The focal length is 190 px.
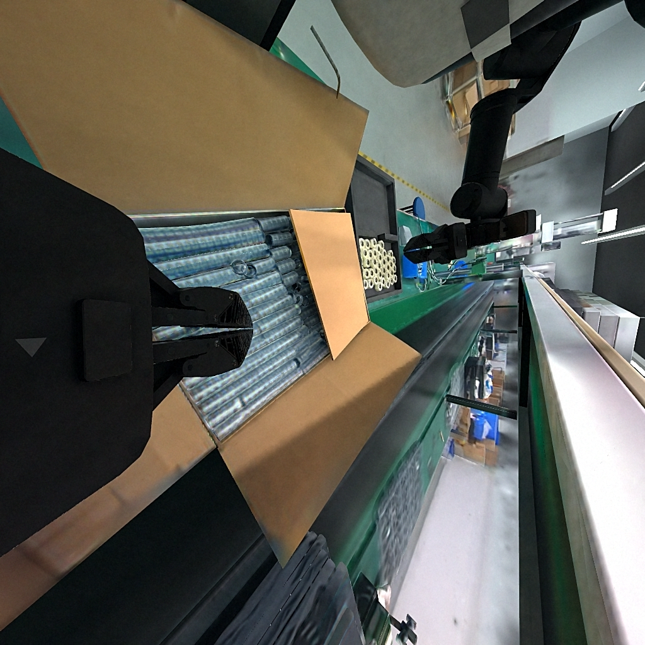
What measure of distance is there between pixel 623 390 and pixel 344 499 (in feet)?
2.38

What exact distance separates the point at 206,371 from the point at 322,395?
20.4 cm

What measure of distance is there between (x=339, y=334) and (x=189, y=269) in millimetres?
229

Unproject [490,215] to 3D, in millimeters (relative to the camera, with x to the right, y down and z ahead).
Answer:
(437, -280, 501)

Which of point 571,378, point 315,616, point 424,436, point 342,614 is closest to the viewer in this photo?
point 571,378

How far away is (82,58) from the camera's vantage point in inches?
4.43

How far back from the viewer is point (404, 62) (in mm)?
171

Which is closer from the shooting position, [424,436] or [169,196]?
[169,196]

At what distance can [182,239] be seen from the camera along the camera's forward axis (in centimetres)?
19.9

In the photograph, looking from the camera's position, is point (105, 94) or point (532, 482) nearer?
point (105, 94)

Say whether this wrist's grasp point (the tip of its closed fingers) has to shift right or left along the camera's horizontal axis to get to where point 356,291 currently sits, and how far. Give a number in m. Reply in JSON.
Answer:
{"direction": "right", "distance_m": 0.146}

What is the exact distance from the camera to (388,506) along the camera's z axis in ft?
2.71

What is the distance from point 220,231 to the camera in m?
0.22

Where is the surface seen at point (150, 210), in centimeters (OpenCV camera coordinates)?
(-15.7, -10.2, 17.5)

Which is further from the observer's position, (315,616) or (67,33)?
(315,616)

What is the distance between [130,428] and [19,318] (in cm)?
3.9

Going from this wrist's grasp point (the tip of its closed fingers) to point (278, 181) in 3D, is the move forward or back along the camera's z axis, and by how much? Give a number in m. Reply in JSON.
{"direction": "forward", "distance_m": 0.051}

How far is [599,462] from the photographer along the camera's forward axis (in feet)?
0.35

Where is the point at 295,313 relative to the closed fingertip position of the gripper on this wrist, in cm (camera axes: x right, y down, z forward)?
(3.3, -2.0, 9.9)

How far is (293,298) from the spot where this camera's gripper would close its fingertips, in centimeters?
10.6

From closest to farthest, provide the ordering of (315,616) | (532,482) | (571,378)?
(571,378) → (315,616) → (532,482)

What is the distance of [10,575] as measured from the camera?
0.13 m

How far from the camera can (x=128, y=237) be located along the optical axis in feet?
0.20

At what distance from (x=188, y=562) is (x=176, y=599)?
0.161 ft

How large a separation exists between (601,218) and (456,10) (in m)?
0.97

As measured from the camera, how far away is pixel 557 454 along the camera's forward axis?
0.460 feet

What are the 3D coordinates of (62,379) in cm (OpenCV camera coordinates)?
(-6.1, 1.3, 4.5)
